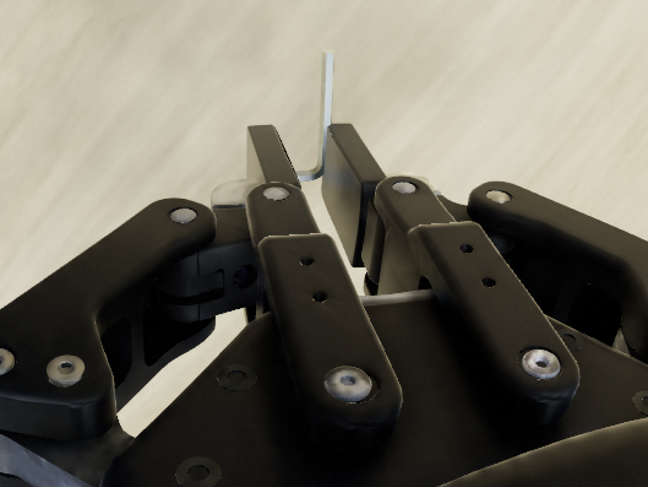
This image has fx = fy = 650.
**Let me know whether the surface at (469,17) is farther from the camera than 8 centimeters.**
Yes

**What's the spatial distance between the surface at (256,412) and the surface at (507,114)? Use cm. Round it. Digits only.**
18

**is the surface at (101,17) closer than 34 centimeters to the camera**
Yes

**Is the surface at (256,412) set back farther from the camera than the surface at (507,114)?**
No

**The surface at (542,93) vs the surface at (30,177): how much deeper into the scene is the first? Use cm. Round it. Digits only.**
3

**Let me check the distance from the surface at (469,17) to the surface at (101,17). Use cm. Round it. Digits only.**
12

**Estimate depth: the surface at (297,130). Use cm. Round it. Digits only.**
21

